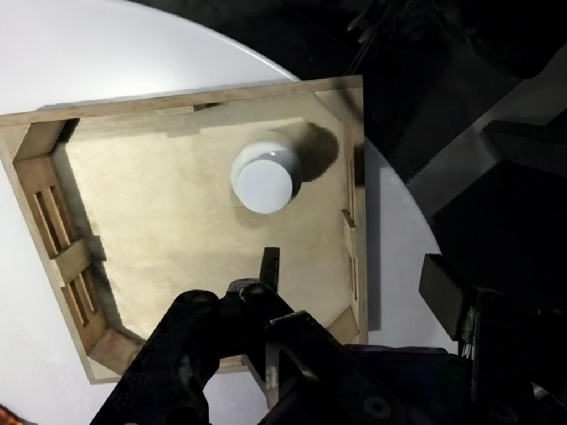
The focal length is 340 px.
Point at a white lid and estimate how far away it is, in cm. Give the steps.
Position in the image: (271, 178)
Edges: (264, 156), (264, 214)
Size in pixels = 214 - 156 = 58 px
Real size ~ 4.1 cm
Depth = focal length * real size / size in pixels = 340 * 4.1 / 58 = 24.0 cm
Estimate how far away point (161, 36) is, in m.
0.294
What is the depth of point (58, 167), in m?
0.330
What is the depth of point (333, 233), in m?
0.356
